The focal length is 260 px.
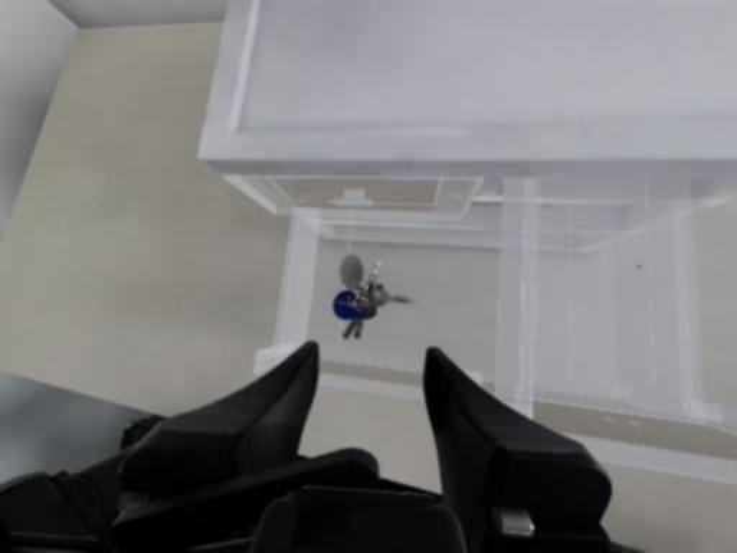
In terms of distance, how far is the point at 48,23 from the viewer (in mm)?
515

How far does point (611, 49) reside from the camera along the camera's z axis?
0.434 ft

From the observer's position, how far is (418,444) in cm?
33.2

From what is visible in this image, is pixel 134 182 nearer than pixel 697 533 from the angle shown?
No

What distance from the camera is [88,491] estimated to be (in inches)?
10.43

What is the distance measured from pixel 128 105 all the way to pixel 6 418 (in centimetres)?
69.0

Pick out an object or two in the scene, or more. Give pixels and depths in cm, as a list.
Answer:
- keys (362, 300): 26.6 cm

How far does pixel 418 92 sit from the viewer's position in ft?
0.48

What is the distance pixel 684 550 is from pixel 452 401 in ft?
1.45

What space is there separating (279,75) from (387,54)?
0.222 feet

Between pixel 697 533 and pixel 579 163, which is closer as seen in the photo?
pixel 579 163

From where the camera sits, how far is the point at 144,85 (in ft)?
1.64

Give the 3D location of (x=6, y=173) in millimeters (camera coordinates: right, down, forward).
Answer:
(-684, -194, 494)

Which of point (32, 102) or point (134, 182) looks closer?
point (134, 182)

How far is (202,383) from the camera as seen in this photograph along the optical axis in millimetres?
391

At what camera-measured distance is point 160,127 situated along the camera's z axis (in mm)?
477

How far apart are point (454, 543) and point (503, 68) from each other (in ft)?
0.62

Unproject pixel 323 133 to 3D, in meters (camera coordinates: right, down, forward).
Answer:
(-0.026, -0.081, 0.148)
